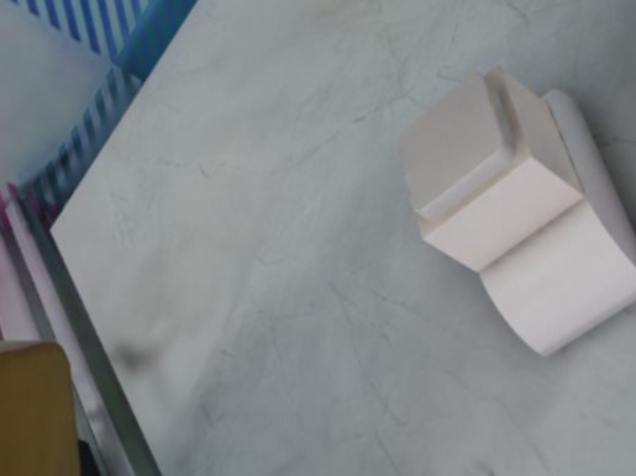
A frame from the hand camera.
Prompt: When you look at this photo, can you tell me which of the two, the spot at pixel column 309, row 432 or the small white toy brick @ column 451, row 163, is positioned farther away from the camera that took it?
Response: spot at pixel column 309, row 432

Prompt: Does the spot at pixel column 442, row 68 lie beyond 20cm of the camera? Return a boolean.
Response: True

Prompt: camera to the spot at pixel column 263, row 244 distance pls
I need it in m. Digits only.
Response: 0.347

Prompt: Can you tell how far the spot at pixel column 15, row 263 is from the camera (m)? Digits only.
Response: 0.532

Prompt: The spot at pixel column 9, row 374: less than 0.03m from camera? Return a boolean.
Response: False

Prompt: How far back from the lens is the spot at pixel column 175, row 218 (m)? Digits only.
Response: 0.404

